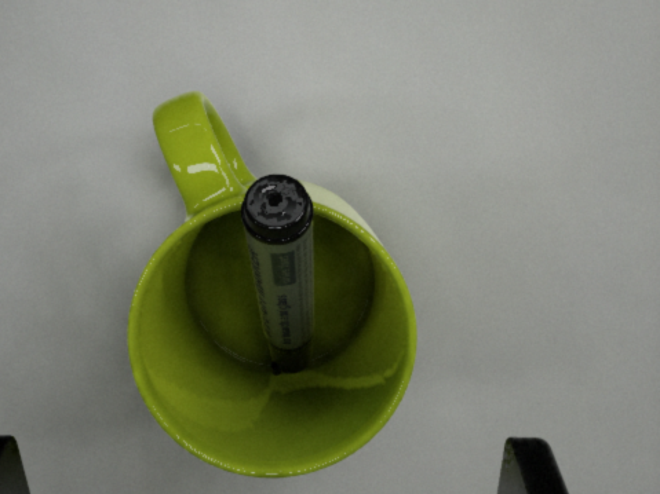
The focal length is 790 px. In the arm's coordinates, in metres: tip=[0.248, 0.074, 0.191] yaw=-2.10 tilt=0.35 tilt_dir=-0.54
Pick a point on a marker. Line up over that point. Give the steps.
Marker: pixel (284, 204)
Where the gripper would land: (280, 311)
Error right in the image ~ 0.002 m
Error up in the image ~ 0.037 m
Image right, in the arm's axes = (cos(yaw), sin(yaw)) = (cos(-2.10), sin(-2.10)) = (-0.505, -0.863)
Image up, in the arm's axes = (-sin(yaw), cos(yaw)) = (0.863, -0.505)
Move = error right * image right + error up * image up = 0.002 * (-0.505, -0.863) + 0.037 * (0.863, -0.505) = (0.031, -0.020) m
New position = tip + move = (0.248, 0.074) + (0.031, -0.020) = (0.279, 0.054) m
Length of the move = sqrt(0.031**2 + (-0.020)**2) = 0.037 m
Lined up before the move (within 0.02 m)? 0.037 >= 0.02, so no
